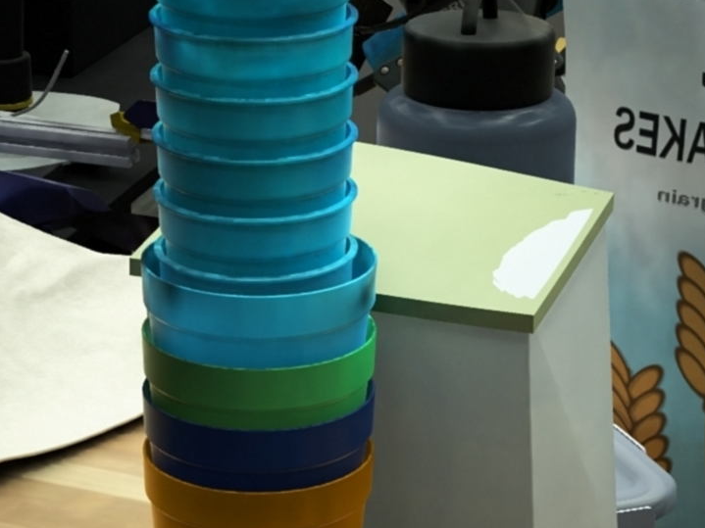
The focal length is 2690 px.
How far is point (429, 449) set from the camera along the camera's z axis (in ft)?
3.450

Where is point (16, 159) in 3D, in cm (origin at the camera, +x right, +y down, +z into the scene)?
(-28.1, -8.8, 224.3)

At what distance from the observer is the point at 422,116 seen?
1.184m

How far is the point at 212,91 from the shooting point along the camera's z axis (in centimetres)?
94.6

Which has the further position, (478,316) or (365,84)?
(365,84)

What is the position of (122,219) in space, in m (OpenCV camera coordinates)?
(-0.172, -0.033, 2.010)

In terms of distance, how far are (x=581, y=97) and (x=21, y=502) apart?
0.348 meters

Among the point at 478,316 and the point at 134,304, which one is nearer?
the point at 478,316

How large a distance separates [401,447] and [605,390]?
0.102 meters

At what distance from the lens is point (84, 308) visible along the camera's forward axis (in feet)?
5.274

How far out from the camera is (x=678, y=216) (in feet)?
4.107

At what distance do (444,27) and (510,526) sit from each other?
0.836 ft

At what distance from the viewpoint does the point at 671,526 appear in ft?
4.247

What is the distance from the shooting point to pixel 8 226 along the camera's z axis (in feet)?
5.652

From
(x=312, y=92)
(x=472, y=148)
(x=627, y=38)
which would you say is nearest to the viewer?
(x=312, y=92)

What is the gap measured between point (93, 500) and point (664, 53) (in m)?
0.367

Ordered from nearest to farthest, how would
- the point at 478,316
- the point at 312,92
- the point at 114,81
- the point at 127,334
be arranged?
the point at 312,92 → the point at 478,316 → the point at 127,334 → the point at 114,81

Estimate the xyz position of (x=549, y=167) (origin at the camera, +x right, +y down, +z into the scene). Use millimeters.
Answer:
(87, -43, 1190)

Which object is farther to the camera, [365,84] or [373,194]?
[365,84]

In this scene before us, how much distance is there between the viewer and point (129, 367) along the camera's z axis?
59.62 inches

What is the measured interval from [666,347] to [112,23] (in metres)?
1.394

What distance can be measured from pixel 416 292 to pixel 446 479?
79 mm

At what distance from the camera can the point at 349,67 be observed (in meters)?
0.981
